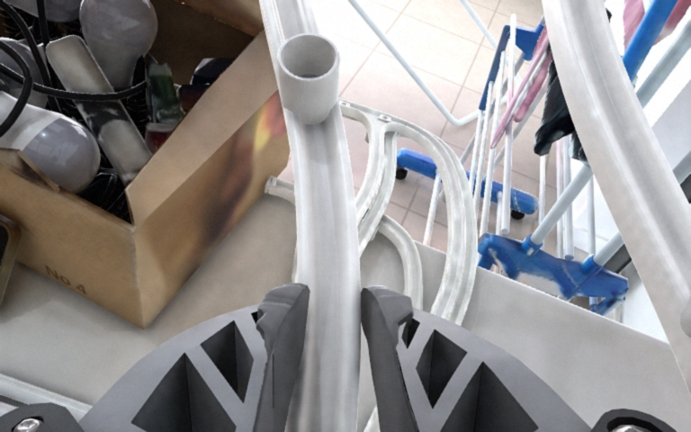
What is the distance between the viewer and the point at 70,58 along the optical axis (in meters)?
0.411

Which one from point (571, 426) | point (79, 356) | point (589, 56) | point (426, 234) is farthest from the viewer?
point (426, 234)

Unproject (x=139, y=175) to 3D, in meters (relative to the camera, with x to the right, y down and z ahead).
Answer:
(-0.126, -0.024, 0.328)

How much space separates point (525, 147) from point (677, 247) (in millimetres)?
1890

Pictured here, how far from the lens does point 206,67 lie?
442mm

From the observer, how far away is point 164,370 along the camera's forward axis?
2.85 inches

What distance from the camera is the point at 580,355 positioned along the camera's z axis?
19.29 inches

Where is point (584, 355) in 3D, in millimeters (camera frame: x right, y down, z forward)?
(219, 128, 491)

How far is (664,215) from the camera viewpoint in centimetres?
13.1

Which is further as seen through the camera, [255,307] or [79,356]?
[79,356]

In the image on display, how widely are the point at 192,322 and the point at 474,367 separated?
1.272 feet

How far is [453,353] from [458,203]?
450mm

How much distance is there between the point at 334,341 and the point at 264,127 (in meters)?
0.356

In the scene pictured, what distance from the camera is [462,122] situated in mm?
1894

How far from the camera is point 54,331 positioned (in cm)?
40.1

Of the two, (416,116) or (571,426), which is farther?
(416,116)

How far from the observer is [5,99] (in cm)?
36.5
